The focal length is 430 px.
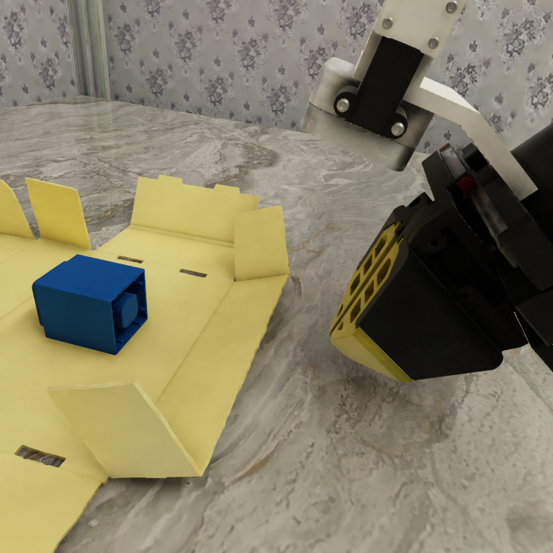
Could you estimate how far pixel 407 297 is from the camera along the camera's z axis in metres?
0.160

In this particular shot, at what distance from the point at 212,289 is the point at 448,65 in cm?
60.2

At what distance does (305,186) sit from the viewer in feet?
1.506

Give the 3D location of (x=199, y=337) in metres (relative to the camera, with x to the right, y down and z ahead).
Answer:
(-0.040, 0.032, 0.226)

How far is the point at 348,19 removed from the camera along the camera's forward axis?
2.202 ft

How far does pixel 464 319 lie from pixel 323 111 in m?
0.092

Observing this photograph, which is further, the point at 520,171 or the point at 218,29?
the point at 218,29

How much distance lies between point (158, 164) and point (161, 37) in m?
0.412

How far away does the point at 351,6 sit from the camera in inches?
26.05

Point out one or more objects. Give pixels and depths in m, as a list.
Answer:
- small blue block [75,293]: 0.194 m

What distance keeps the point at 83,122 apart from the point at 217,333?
50.7 cm

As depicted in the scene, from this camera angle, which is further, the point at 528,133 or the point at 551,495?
the point at 528,133

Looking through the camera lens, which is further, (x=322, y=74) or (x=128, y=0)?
(x=128, y=0)

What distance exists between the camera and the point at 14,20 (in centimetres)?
64.4

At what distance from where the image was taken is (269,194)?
42.7cm

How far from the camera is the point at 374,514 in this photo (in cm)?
15.5

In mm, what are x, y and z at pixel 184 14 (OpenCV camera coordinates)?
(-155, -441, 728)

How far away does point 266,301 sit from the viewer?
0.240 m
